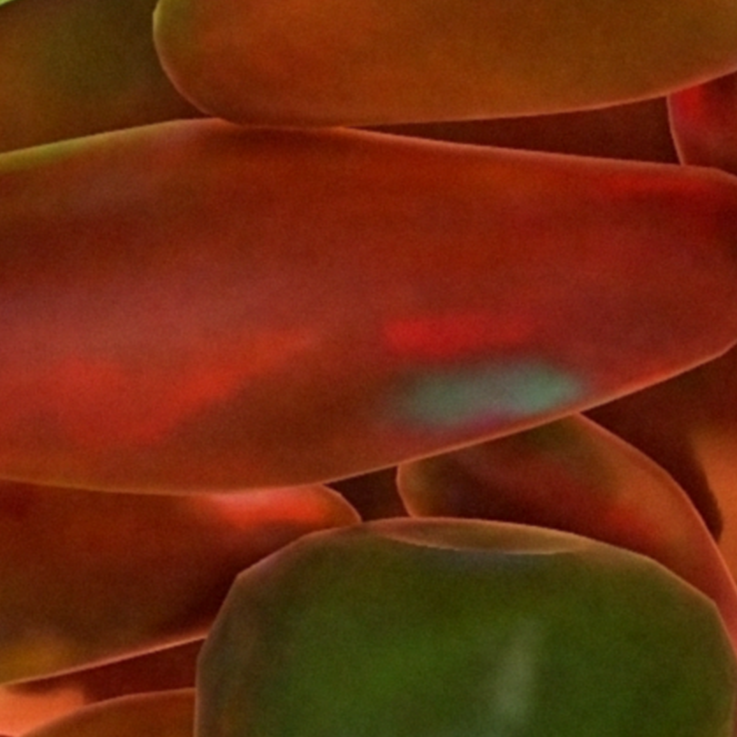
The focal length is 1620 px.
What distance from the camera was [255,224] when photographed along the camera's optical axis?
0.412ft

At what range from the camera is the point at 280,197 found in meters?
0.13

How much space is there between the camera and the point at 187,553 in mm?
156

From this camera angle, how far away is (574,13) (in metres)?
0.10

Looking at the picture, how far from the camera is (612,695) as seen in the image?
0.11m

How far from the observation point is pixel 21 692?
199 millimetres

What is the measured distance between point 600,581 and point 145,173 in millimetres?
47

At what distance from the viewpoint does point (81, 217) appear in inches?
5.04

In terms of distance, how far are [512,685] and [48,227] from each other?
0.164 ft

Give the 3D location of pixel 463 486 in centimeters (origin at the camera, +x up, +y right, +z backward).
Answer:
(-1.2, 0.9, -16.0)

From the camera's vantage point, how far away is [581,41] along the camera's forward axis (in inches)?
4.24

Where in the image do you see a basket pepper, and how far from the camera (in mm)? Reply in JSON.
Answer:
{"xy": [83, 268], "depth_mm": 127}

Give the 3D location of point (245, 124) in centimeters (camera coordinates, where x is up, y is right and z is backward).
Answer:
(1.9, -0.9, -13.0)
